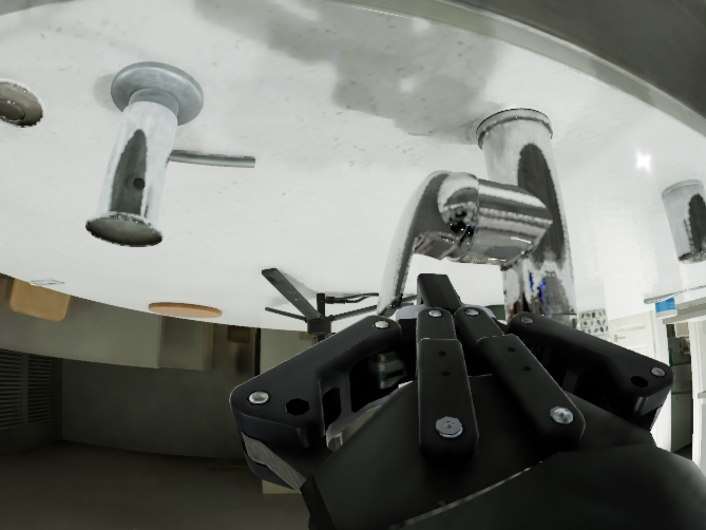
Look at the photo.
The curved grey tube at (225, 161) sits 9.5in from the camera.
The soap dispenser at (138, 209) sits 5.9in from the camera.
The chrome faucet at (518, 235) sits 6.8in from the camera.
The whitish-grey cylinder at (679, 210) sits 9.9in from the camera.
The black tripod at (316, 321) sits 25.6in from the camera.
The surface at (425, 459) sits 2.8in from the camera.
